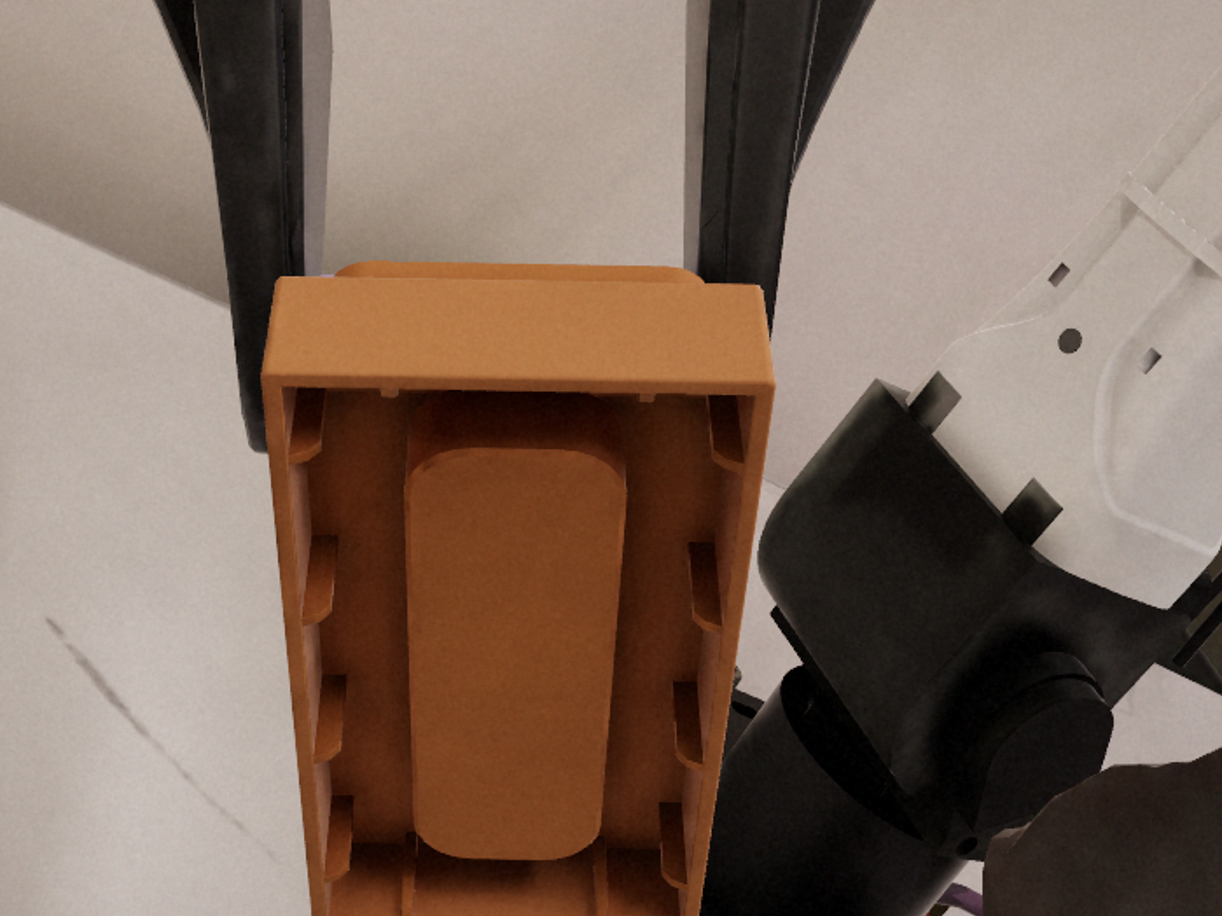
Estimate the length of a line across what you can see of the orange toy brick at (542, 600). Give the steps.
Actual span ≈ 3.2 cm
Endpoints: (281, 595), (744, 605)
Span in pixels = √((744 - 281)² + (605 - 595)²) = 463 px
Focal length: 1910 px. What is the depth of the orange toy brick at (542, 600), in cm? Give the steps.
Depth = focal length × actual span / span in pixels = 1910 × 3.2 / 463 = 13.2 cm
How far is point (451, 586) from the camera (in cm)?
13.3
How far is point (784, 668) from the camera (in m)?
0.67
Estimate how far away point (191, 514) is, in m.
0.56
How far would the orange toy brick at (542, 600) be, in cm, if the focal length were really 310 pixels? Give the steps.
Depth = focal length × actual span / span in pixels = 310 × 3.2 / 463 = 2.1 cm
